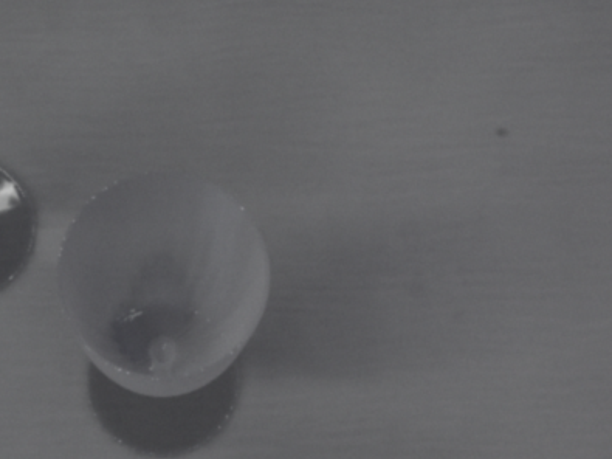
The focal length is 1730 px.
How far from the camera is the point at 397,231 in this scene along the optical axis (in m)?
0.659

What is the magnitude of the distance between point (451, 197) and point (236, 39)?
0.103 metres

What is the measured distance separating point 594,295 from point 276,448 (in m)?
0.134

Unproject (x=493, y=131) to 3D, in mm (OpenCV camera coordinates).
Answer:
(72, -38, 671)

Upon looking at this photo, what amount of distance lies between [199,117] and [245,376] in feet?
0.332

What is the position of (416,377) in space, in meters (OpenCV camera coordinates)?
(0.041, 0.055, 0.648)

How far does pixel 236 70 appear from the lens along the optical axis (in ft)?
2.190

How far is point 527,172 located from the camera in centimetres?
66.8

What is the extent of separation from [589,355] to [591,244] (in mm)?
43

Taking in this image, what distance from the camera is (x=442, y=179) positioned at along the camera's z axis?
0.665m

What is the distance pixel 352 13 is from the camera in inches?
26.63

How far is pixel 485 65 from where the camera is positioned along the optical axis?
26.63 inches

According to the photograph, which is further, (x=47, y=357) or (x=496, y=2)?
(x=496, y=2)

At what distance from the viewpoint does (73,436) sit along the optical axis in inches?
24.92

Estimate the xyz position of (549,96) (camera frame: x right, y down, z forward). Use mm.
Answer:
(95, -52, 676)

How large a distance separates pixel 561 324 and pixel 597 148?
7.1 cm

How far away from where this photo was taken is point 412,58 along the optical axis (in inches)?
26.56

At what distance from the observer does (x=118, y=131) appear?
65.9cm

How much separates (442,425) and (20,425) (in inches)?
6.12
